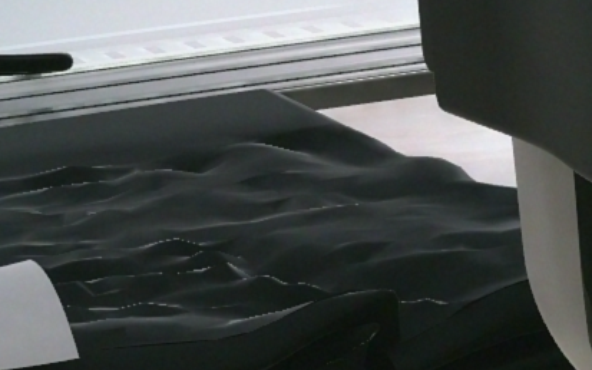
From the viewpoint of this photo, pixel <505, 158> is 0.65m away.
Relative to the camera, pixel <126, 287> sits at a depth of 0.48m.
The depth at pixel <533, 197> is 0.39m.
Pixel <162, 369> lies at roughly 0.44m from the camera.
Of the pair pixel <220, 119> and pixel <109, 336>, the one farther out is pixel <220, 119>.
Looking through the camera, pixel <12, 294> is about 0.44m away.
